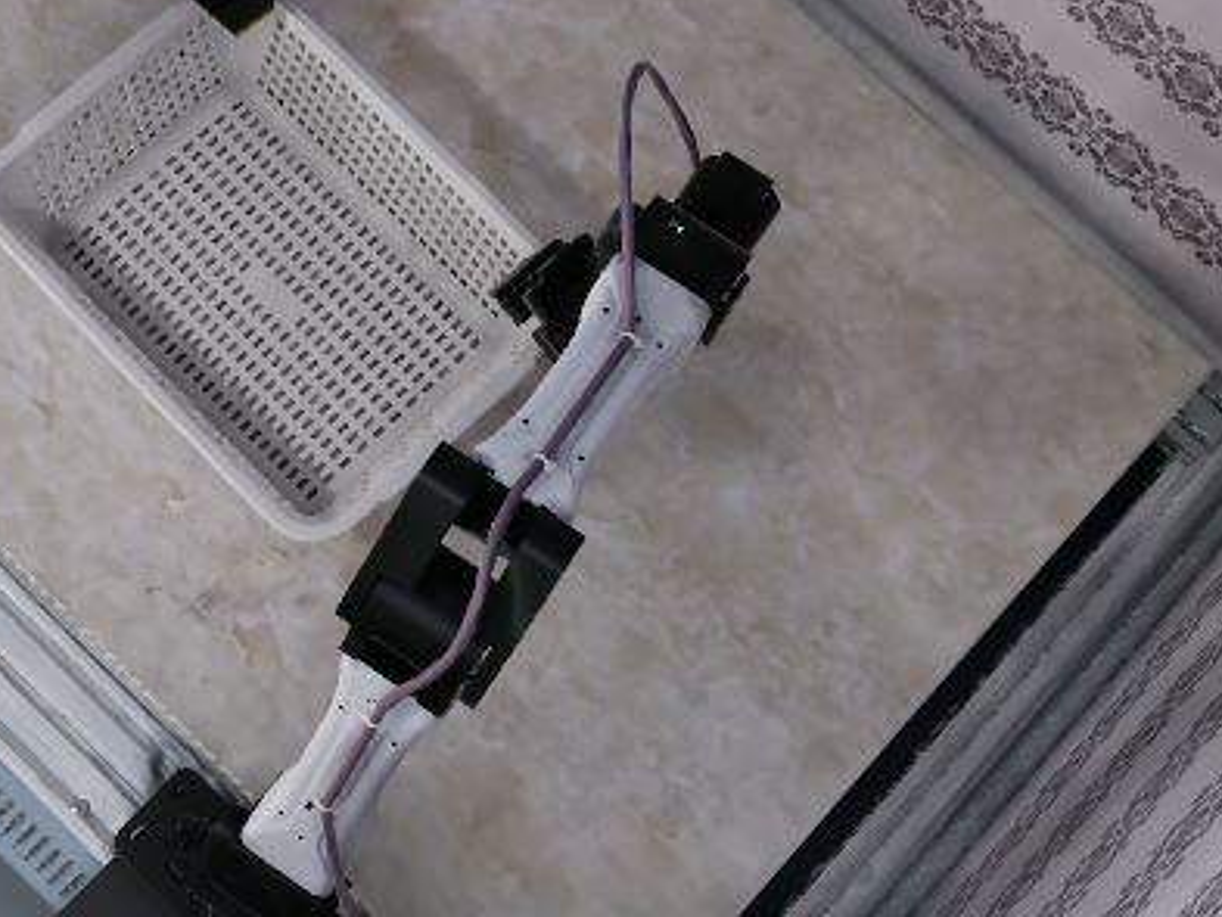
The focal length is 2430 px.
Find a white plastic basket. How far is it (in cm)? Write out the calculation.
Pixel: (51, 271)
Endpoints: (91, 68), (461, 438)
Apparent size = √((461 − 91)² + (438 − 68)²) = 523 px
Real size ≈ 35.5 cm
Distance = focal length × real size ÷ apparent size = 2430 × 35.5 ÷ 523 = 164.9 cm
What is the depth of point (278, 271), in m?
1.716
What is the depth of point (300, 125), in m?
1.736
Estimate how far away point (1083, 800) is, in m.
1.454
